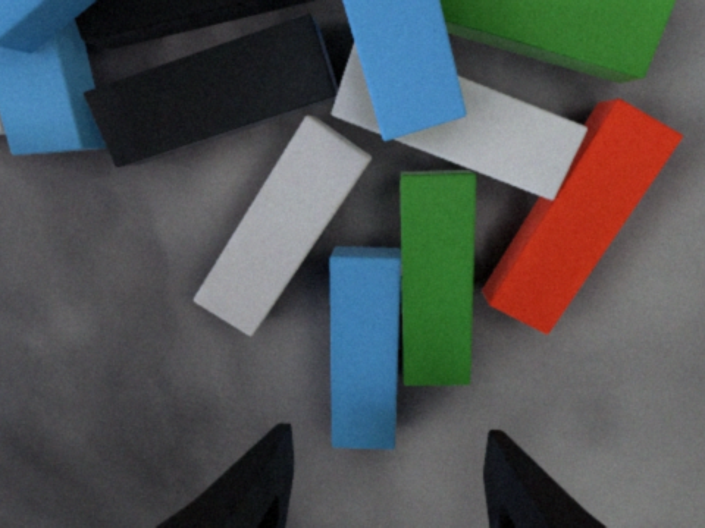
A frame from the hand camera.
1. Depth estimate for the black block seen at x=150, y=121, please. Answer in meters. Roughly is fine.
0.10 m
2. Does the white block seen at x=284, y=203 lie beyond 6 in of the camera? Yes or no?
no
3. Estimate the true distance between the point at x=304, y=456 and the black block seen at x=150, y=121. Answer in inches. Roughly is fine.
4 in
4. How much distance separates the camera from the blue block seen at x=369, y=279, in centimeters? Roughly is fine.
11 cm
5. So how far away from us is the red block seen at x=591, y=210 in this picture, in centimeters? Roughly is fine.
10 cm
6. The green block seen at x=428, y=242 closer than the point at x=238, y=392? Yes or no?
yes
